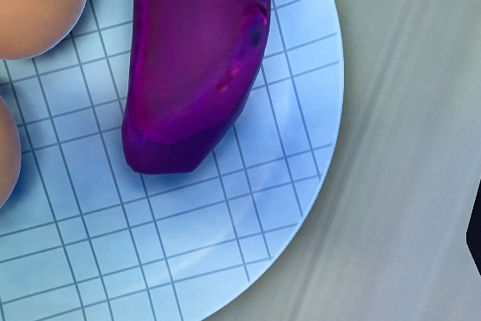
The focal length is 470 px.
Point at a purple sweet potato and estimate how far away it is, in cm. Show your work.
Pixel: (212, 62)
Endpoints: (130, 65), (256, 76)
Size in pixels = sqrt((256 - 130)^2 + (76 - 65)^2) = 126 px
Physical size ≈ 4.9 cm
Distance from the camera = focal length * physical size / size in pixels = 470 * 4.9 / 126 = 18.3 cm
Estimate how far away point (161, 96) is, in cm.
17.3
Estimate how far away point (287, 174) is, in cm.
22.0
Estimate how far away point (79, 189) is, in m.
0.219
